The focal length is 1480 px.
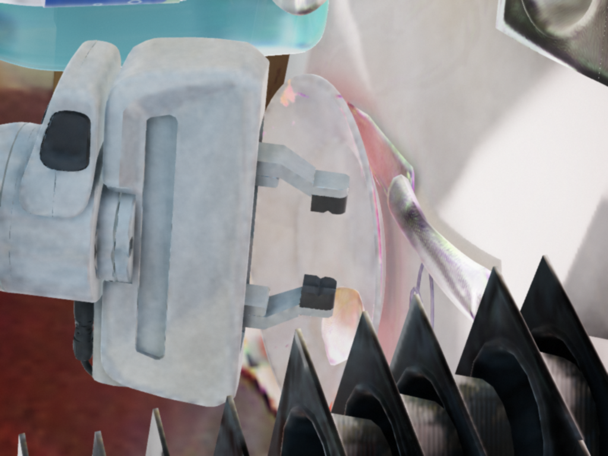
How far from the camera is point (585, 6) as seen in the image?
594 mm

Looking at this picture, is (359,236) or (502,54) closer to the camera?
(502,54)

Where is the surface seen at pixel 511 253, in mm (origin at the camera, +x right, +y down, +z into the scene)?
(98, 12, 696)

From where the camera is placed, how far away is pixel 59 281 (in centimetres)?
73.7

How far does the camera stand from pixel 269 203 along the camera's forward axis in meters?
1.02

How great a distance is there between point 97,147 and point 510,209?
7.87 inches

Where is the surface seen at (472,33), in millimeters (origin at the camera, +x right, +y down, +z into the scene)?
(82, -94, 719)

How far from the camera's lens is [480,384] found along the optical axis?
590mm

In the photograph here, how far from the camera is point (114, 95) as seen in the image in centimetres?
70.1

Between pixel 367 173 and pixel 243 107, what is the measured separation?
0.14m

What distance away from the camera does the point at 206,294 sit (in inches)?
29.95

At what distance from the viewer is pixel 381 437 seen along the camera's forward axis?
0.55 metres

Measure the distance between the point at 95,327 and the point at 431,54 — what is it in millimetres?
230

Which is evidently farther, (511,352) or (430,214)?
(430,214)

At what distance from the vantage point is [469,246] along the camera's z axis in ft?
2.43

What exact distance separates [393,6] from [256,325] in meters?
0.19

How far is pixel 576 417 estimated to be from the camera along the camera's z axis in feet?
1.84

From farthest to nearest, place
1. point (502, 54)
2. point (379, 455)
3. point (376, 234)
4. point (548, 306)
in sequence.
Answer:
point (376, 234)
point (502, 54)
point (548, 306)
point (379, 455)

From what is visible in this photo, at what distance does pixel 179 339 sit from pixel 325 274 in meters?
0.20

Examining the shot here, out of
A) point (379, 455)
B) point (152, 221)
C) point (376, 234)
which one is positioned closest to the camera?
point (379, 455)

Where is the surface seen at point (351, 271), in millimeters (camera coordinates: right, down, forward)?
(29, 27, 905)

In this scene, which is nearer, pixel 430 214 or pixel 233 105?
pixel 233 105

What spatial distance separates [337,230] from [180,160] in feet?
0.72
